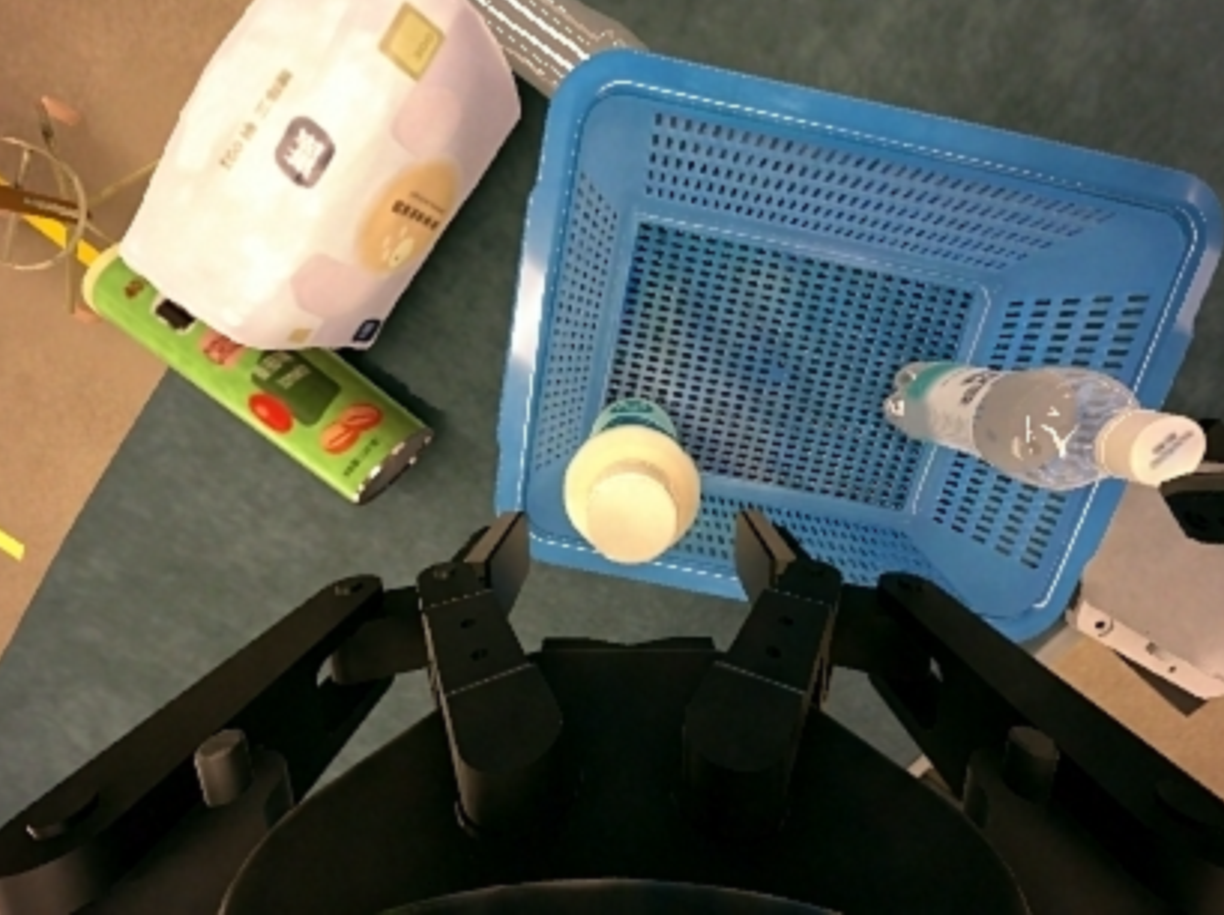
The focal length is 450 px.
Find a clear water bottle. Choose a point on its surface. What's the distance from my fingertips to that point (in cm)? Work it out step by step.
Where the fingertips would meet: pixel (631, 539), depth ≈ 14.9 cm
Clear water bottle: pixel (1069, 411), depth ≈ 20.5 cm
Ahead = object depth - fingertip depth = 20.5 - 14.9 = 5.6 cm
Right of the fingertips ≈ 19.8 cm
Down from the fingertips ≈ -4.5 cm
Total distance = sqrt(ahead^2 + right^2 + down^2) = sqrt(5.6^2 + 19.8^2 + (-4.5)^2) = 21.1 cm
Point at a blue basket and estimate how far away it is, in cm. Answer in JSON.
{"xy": [585, 133], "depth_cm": 22.3}
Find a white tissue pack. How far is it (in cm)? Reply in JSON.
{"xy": [303, 255], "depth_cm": 22.7}
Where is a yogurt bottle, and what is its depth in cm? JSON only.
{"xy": [656, 435], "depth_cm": 20.5}
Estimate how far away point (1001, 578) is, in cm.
29.3
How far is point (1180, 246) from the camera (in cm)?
23.2
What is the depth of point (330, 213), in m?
0.223
